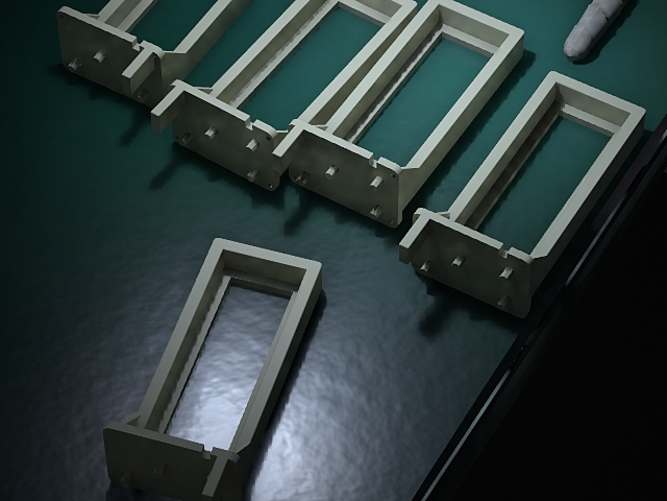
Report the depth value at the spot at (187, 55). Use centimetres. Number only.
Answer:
122.6
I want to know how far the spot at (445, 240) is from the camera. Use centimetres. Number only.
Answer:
112.9
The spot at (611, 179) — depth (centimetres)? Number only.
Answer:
119.0
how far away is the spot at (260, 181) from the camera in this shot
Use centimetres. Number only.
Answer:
118.7
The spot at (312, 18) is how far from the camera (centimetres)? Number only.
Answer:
125.5
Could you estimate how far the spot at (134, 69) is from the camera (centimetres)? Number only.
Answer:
118.2
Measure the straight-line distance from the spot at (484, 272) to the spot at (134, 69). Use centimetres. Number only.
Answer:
19.5
